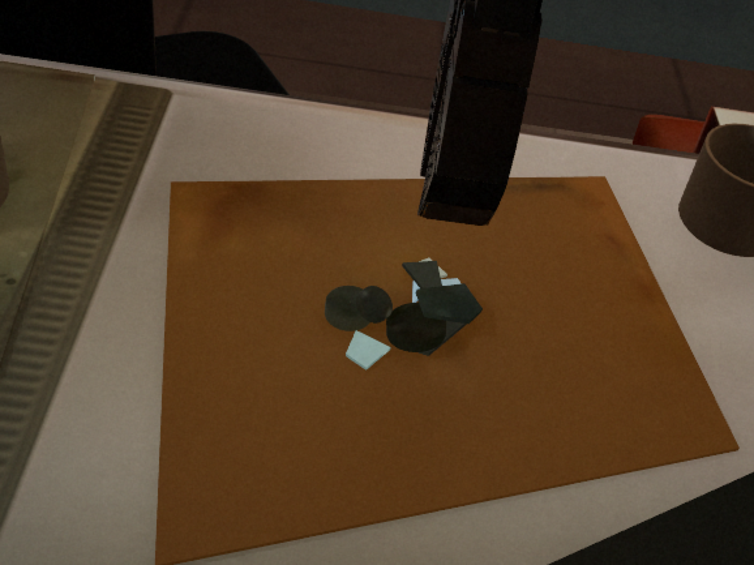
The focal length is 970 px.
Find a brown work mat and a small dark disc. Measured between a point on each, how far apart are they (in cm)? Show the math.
Brown work mat: pixel (545, 349), depth ~ 43.4 cm
Small dark disc: pixel (429, 333), depth ~ 41.3 cm
Offset in the image plane ~ 5.1 cm
Depth offset = 43.4 - 41.3 = 2.1 cm
Straight-line distance = sqrt(offset in the image plane**2 + depth offset**2) = sqrt(5.1**2 + 2.1**2) = 5.5 cm
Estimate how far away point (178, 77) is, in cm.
124.1
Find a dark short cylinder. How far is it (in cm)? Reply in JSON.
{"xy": [341, 299], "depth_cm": 42.1}
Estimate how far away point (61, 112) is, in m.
0.490
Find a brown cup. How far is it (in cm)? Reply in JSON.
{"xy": [742, 184], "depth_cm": 48.5}
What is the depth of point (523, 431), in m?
0.398
